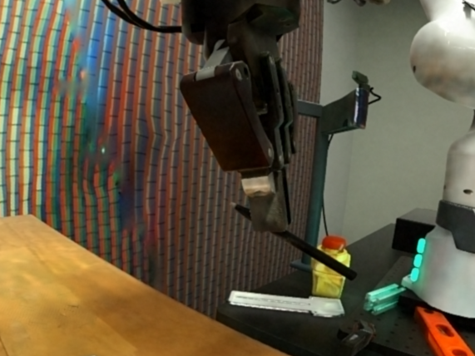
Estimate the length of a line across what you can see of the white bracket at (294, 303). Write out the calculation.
Physical span ≈ 17.1 cm
Edge pixels: (227, 298), (343, 308)
Span in pixels = √((343 - 227)² + (308 - 298)²) = 116 px
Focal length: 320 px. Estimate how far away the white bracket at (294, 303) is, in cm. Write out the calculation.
Depth = focal length × physical span / span in pixels = 320 × 17.1 / 116 = 47.2 cm
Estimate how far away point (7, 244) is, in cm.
34.6
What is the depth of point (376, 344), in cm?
33.5
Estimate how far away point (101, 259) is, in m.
0.338
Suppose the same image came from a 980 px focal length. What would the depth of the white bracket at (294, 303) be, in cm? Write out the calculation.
Depth = focal length × physical span / span in pixels = 980 × 17.1 / 116 = 144.5 cm
